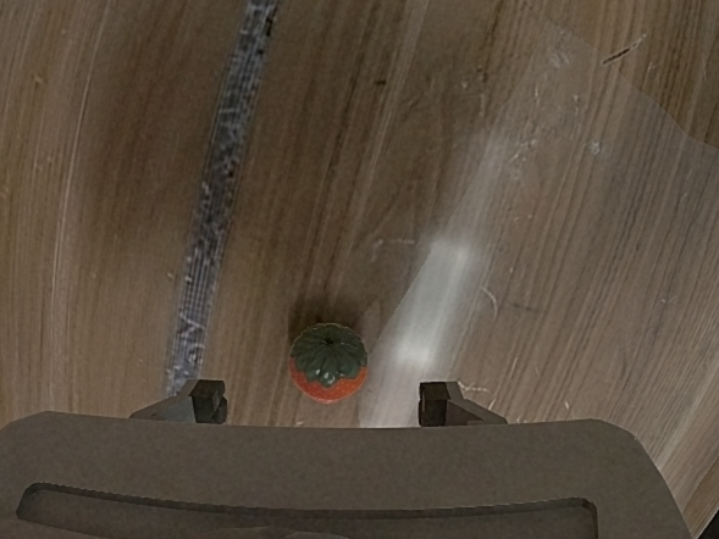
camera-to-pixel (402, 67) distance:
24.7cm.
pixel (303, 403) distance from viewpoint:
29.7cm.
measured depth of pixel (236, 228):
26.9cm.
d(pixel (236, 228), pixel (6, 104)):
17.5cm.
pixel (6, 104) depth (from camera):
24.5cm.
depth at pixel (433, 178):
26.2cm.
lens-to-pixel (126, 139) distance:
25.4cm.
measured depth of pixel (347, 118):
25.4cm.
